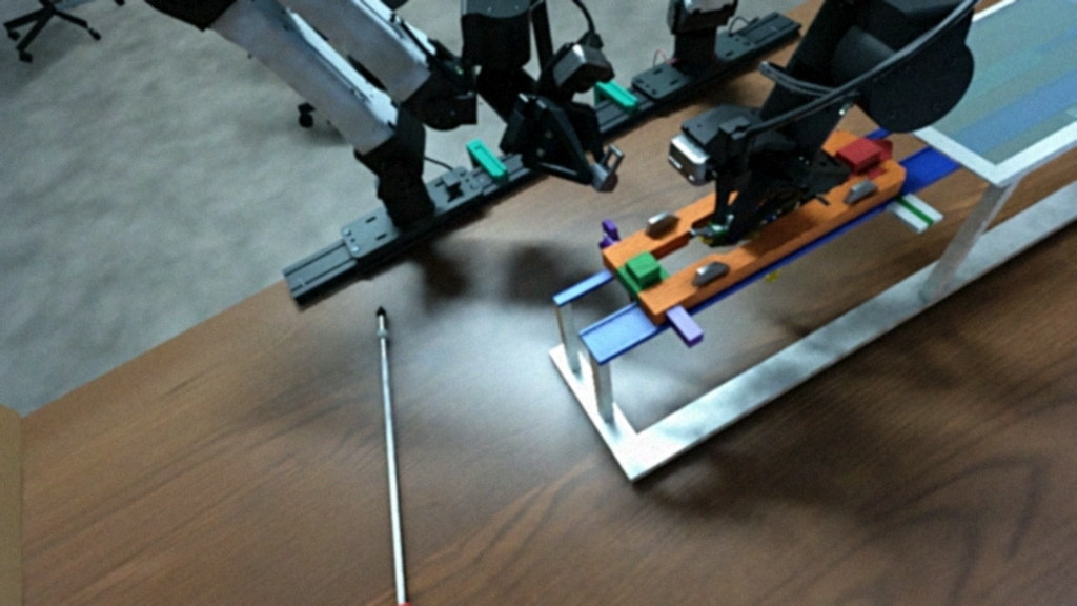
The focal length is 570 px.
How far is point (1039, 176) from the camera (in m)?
0.710
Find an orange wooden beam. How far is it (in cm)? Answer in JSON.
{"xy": [795, 222], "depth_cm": 50.8}
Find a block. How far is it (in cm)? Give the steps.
Position in the image: (652, 271)
Endpoints: (625, 289), (657, 260)
Size in the image = sqrt((657 - 625)^2 + (289 - 260)^2) = 43 px
Physical size ≈ 3.8 cm
Depth = focal length * physical size / size in the image = 570 * 3.8 / 43 = 50.4 cm
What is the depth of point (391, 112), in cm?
67.4
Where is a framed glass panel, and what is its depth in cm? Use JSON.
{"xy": [992, 120], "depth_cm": 50.7}
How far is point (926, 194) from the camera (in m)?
0.720
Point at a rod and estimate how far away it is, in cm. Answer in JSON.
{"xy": [382, 312], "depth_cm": 72.3}
